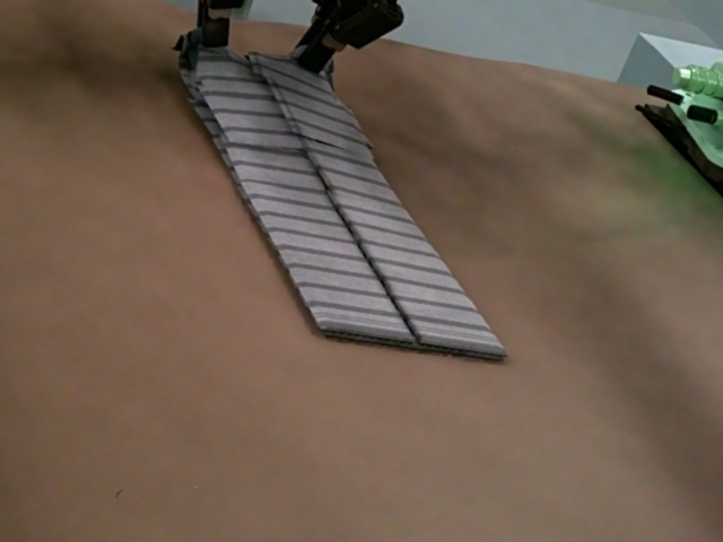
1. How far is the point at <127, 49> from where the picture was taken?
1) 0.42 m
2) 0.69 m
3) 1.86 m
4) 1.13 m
3) 1.86 m
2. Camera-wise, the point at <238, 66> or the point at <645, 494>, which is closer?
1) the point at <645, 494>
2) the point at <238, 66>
1) the point at <645, 494>
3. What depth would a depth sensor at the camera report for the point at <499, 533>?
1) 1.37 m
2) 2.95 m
1) 1.37 m
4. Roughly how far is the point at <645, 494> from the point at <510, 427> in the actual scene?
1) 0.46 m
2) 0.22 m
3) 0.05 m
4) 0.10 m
4) 0.10 m
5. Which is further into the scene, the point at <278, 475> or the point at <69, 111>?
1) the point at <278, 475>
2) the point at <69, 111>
2) the point at <69, 111>
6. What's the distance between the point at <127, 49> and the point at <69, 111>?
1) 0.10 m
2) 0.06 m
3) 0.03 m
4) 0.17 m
4) 0.17 m
